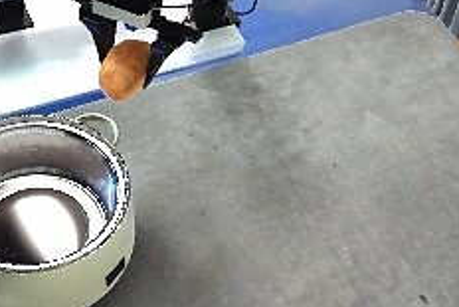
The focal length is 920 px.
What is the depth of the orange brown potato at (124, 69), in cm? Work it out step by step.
Real size ≈ 7.7 cm
Endpoints: (124, 40), (124, 100)
Size in pixels = 100 - 40 = 60 px
Distance = focal length * real size / size in pixels = 920 * 7.7 / 60 = 118.1 cm
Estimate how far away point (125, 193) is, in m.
1.134
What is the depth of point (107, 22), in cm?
114.1
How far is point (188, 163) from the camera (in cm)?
133.9
